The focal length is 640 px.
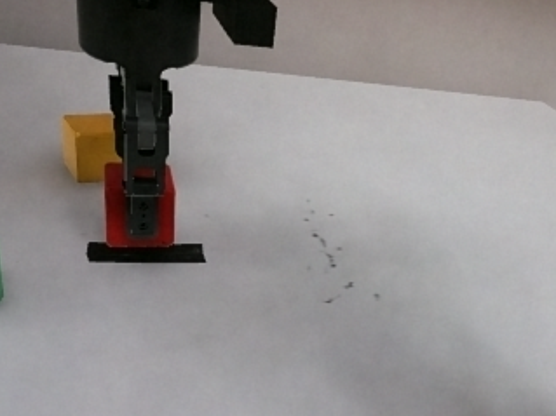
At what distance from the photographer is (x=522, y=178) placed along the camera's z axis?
30.09 inches

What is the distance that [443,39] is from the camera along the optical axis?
1048 millimetres

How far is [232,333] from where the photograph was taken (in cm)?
43.2

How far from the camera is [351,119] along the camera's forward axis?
0.881 m

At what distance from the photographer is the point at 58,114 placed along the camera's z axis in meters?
0.755

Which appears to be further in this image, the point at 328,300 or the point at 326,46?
the point at 326,46

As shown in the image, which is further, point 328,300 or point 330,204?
point 330,204

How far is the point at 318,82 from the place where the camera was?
1021mm

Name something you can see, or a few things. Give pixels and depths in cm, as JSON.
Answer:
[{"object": "red block", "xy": [168, 204], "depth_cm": 48.0}]

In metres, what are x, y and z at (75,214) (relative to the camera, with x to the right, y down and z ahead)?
(-0.163, 0.007, 0.555)

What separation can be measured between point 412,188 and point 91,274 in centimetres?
35.7

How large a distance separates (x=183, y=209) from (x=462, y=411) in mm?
309

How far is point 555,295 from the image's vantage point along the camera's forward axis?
522mm

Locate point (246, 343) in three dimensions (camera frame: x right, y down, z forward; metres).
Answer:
(-0.020, 0.090, 0.424)

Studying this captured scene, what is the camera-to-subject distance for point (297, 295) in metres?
0.482

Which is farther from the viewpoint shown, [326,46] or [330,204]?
[326,46]

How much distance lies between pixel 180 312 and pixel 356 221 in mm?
218

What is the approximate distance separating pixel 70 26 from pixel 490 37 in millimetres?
645
